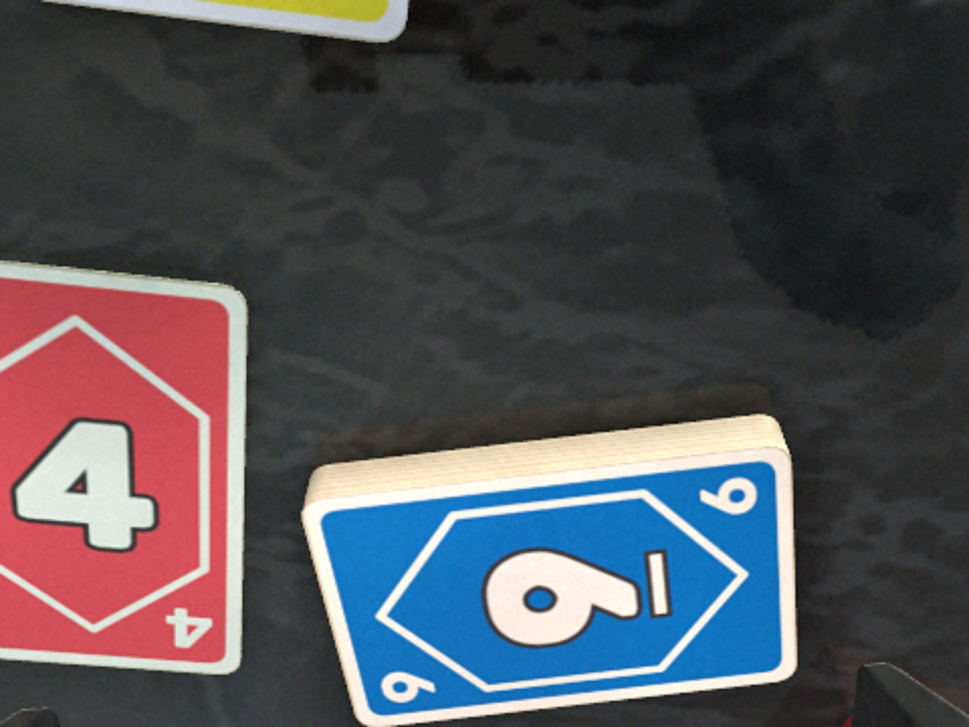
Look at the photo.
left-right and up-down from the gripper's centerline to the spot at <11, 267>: left 8 cm, up 0 cm
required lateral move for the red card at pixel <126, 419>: left
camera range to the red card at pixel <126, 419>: 22 cm
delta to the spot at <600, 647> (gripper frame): right 2 cm, down 7 cm, forward 10 cm
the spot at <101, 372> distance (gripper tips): 13 cm
